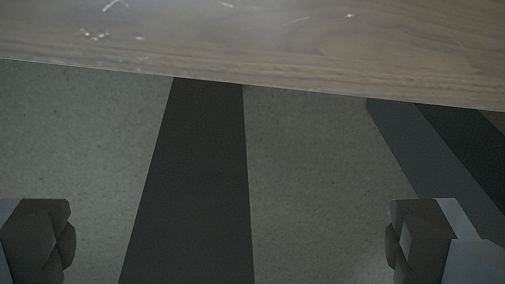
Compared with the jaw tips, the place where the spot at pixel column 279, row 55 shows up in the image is higher.
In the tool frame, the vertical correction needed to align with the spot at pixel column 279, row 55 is 5 cm down.
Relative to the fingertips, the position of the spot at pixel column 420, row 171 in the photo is higher.
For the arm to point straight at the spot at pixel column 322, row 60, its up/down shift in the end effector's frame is 6 cm down.
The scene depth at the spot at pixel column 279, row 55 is 40 cm.
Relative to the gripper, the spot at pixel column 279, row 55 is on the right.
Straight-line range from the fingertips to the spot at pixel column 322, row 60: 29 cm.
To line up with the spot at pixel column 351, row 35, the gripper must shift right.
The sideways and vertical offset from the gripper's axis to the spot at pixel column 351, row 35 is 8 cm right and 4 cm down.
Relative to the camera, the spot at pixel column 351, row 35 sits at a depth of 39 cm.
